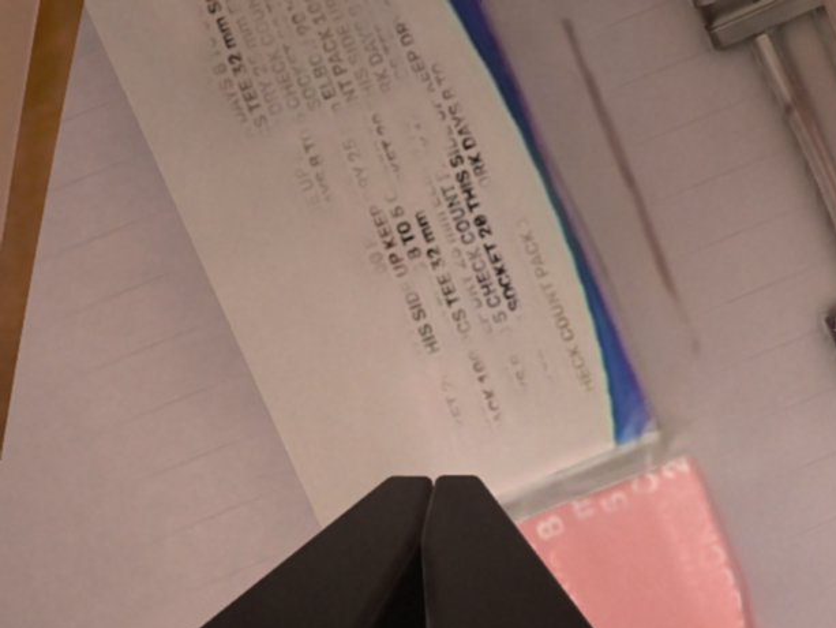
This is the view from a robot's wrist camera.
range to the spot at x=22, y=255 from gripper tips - 4.3 cm
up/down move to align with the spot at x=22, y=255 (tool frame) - up: 2.3 cm
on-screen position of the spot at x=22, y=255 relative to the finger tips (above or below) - above
